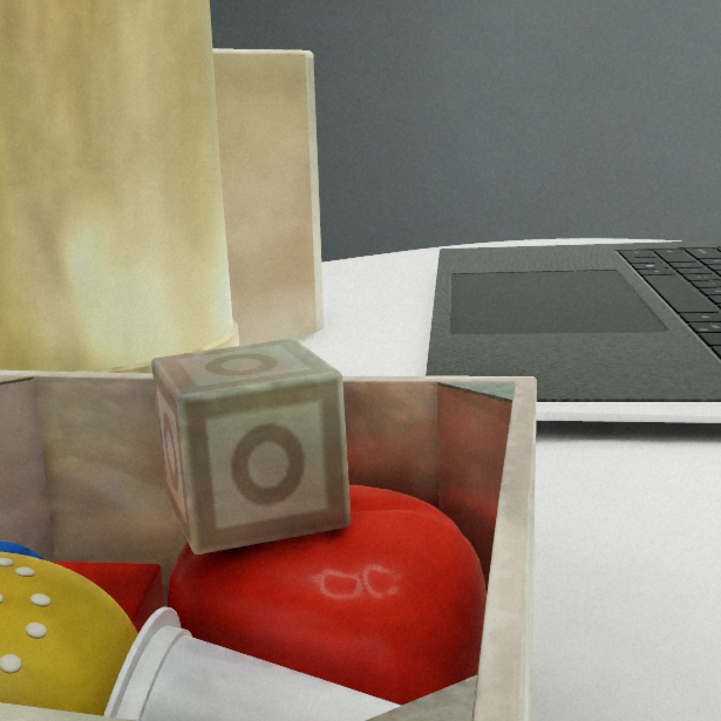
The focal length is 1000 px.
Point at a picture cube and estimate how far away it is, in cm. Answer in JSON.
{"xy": [220, 460], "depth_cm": 17.0}
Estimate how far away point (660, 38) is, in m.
1.72
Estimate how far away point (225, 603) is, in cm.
17.1
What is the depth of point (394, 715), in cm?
9.7
